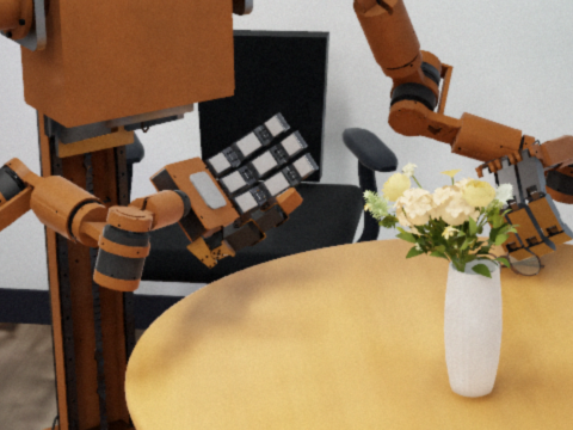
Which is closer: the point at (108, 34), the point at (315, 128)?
The point at (108, 34).
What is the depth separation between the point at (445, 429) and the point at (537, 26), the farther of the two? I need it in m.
1.7 m.
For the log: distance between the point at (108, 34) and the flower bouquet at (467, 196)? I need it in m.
0.7 m.
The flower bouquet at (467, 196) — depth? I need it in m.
2.4 m.
